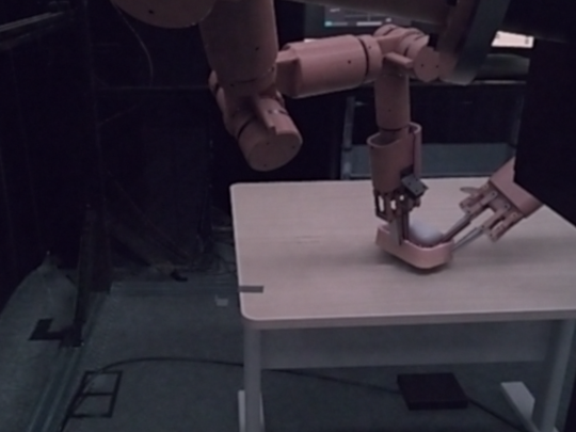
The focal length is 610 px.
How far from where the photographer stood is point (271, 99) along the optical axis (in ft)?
2.253

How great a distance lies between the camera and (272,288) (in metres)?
0.982

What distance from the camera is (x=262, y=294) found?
96.3 centimetres

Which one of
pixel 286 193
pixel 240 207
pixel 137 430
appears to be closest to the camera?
pixel 240 207

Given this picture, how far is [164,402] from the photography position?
5.408ft

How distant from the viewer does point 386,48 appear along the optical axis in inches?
31.79

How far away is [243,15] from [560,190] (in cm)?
29.6

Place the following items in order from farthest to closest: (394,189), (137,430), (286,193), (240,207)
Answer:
(137,430) → (286,193) → (240,207) → (394,189)

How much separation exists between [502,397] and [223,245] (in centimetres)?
125.2

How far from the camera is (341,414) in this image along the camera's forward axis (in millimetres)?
1635

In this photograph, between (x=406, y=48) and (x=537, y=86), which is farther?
(x=406, y=48)

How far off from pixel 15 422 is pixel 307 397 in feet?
2.536

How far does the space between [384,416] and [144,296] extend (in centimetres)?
95.6

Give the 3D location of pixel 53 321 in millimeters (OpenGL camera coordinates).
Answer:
(-781, -353, -1994)

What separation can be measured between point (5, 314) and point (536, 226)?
5.506 feet

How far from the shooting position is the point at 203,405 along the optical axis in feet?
5.390

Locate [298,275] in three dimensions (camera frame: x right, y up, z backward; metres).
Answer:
(0.016, -0.099, -1.024)

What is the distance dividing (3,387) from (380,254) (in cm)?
119.4

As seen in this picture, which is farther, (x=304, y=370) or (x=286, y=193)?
(x=304, y=370)

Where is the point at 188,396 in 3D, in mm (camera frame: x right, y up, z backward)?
(-275, -495, -1676)

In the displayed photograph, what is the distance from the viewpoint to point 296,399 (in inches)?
66.23

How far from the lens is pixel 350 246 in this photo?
3.716 ft

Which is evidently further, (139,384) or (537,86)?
(139,384)
